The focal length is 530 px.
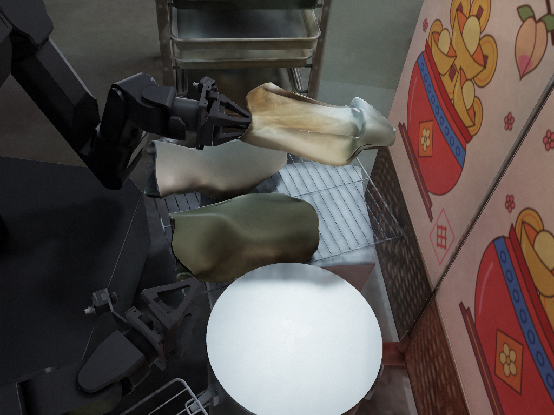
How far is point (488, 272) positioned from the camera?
34.65 inches

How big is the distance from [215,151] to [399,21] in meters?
1.489

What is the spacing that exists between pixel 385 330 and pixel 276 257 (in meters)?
0.440

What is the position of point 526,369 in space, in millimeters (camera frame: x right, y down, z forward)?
(360, 234, 771)

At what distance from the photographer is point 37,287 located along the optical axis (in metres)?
1.135

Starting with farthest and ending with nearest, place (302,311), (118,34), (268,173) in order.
(118,34)
(268,173)
(302,311)

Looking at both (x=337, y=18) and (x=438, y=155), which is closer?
(x=438, y=155)

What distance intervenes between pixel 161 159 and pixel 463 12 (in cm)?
70.3

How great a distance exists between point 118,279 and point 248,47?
685 millimetres

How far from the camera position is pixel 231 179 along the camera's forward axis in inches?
49.79

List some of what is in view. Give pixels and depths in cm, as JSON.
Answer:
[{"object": "silver wire rack", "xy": [155, 393], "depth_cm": 80.0}, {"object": "oven mitt", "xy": [349, 128], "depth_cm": 100.4}]

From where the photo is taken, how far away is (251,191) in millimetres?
1327

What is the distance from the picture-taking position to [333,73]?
2.137 m

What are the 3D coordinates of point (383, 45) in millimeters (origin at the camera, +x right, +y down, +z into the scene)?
(460, -697, 2299)

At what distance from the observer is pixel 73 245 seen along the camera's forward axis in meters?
1.211

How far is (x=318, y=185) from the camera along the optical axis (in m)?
1.362

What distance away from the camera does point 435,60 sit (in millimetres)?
1078

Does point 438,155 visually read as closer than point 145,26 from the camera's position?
Yes
